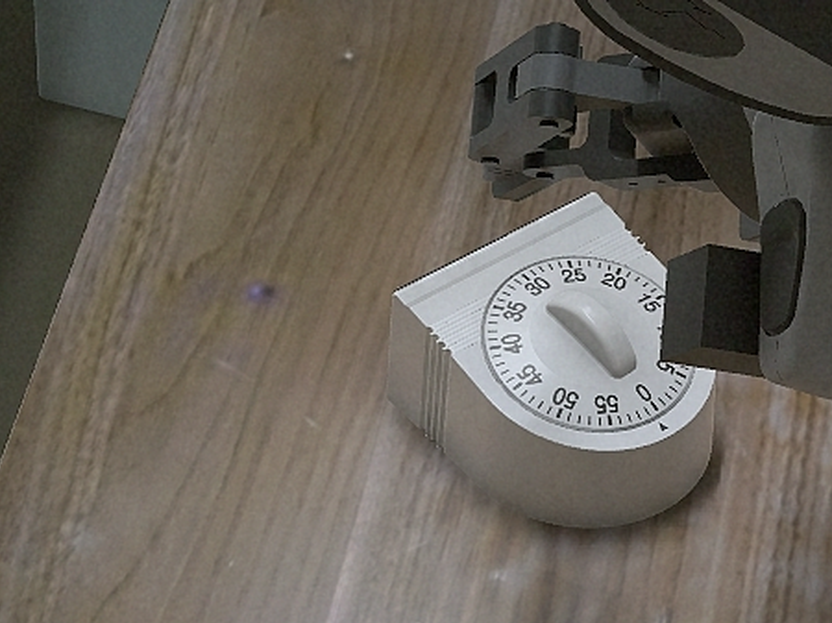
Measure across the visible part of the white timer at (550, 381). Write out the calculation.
Physical size ≈ 9.5 cm
Edges: (482, 246), (622, 524)
Size in pixels = √((622 - 482)² + (524 - 246)²) = 311 px
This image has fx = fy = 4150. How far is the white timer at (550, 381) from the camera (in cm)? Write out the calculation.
Distance = focal length × physical size / size in pixels = 4150 × 9.5 / 311 = 126.8 cm
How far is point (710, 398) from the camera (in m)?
1.236
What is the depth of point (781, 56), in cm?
87.7
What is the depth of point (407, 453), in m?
1.253
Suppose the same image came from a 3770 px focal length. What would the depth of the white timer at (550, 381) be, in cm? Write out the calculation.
Distance = focal length × physical size / size in pixels = 3770 × 9.5 / 311 = 115.2 cm
